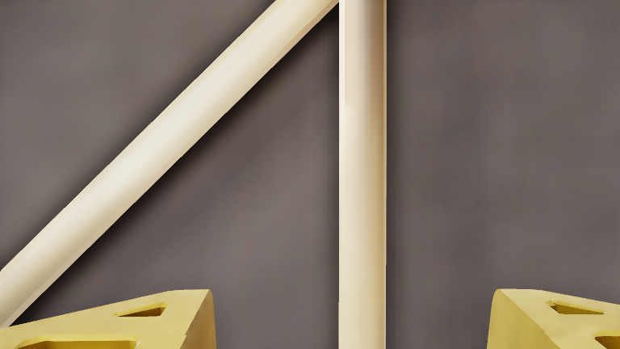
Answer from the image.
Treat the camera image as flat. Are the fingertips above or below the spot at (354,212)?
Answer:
below
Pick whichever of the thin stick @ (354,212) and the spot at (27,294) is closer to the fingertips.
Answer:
the thin stick @ (354,212)
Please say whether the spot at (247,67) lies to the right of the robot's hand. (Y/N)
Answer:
N
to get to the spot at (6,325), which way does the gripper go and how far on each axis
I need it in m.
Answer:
left by 0.058 metres, down by 0.023 metres, forward by 0.028 metres
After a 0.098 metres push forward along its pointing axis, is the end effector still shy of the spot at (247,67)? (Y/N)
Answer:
N
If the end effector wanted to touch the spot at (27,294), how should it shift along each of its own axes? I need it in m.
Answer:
left by 0.054 metres, down by 0.017 metres, forward by 0.029 metres
